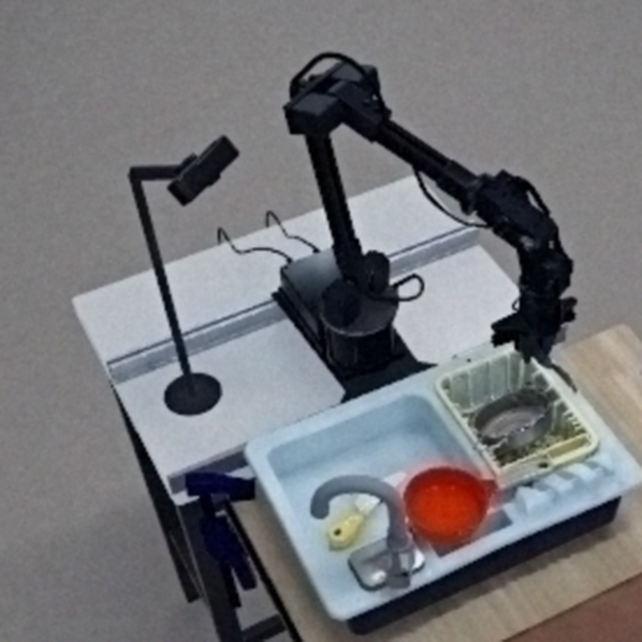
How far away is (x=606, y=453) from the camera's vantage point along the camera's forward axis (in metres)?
1.25

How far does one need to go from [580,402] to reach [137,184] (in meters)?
0.56

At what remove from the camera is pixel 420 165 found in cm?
120.6

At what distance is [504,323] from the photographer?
1239 mm

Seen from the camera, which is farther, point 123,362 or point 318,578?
point 123,362

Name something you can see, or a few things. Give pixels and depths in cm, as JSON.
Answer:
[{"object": "silver metal pot", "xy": [501, 413], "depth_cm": 136.8}, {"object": "orange kitchen utensil", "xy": [436, 508], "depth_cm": 123.6}]

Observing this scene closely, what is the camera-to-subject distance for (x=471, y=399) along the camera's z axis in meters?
1.41

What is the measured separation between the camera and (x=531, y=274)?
1.18m

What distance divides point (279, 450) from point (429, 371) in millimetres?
210

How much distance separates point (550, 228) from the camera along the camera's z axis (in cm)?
116.0

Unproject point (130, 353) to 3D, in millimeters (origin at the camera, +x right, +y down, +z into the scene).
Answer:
(-249, 44, 1542)

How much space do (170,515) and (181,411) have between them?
0.54 m

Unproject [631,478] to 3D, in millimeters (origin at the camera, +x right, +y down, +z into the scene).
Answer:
(346, 174, 1246)

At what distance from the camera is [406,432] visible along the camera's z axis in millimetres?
1399

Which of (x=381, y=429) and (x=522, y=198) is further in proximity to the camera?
(x=381, y=429)

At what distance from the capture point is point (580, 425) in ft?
4.28

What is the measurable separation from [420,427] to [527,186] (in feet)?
1.19
